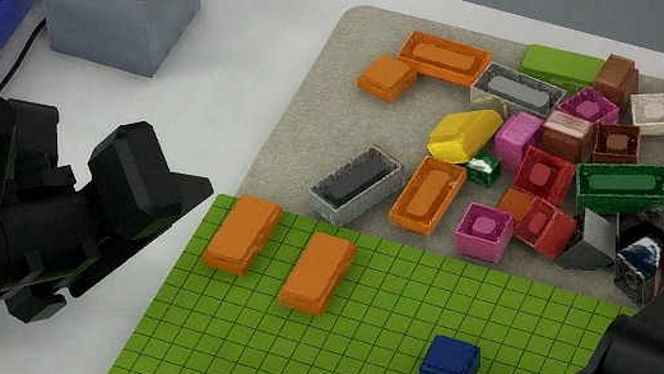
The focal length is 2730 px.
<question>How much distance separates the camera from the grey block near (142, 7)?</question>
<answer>approx. 2.07 meters</answer>
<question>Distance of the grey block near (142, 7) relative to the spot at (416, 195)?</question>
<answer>approx. 0.28 meters</answer>
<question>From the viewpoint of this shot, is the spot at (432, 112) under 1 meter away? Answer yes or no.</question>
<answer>no</answer>
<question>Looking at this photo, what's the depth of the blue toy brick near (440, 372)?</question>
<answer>approx. 1.80 meters</answer>
